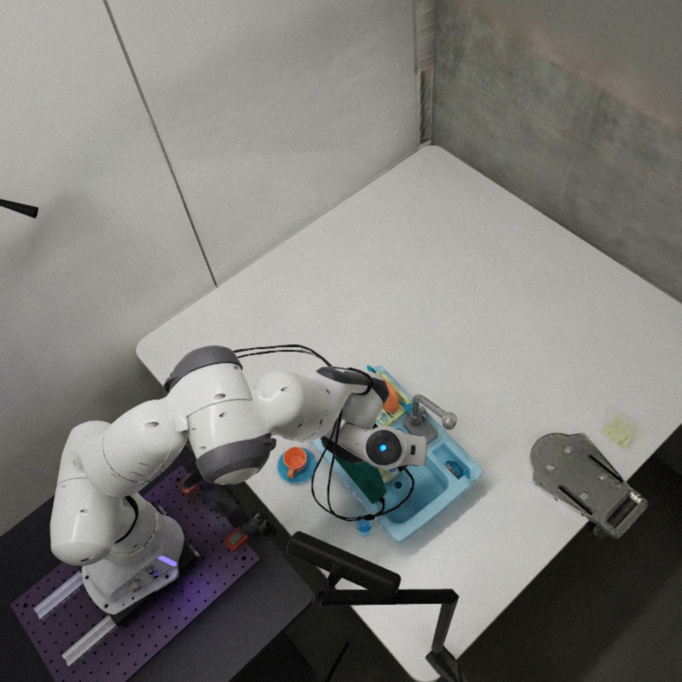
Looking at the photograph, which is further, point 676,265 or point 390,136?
point 390,136

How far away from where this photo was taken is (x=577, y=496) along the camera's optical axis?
158.6 cm

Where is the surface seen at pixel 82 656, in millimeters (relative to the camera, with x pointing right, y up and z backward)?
(-529, -645, -1383)

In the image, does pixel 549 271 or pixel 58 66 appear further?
pixel 549 271

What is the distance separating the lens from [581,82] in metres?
1.714

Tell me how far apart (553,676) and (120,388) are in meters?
1.582

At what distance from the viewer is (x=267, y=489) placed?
1689mm

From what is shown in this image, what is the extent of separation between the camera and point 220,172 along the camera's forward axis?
1802 mm

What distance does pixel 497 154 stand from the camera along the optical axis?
2132 millimetres

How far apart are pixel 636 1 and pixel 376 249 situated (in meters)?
0.944

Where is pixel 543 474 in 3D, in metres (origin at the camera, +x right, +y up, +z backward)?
(0.487, -0.321, -1.624)

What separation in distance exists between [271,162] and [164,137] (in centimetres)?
36.9

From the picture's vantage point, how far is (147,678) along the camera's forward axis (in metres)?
1.368

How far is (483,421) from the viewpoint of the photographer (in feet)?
5.709

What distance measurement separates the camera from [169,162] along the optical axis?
1.667 meters

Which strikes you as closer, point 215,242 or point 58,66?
point 58,66

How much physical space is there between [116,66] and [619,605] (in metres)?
2.091
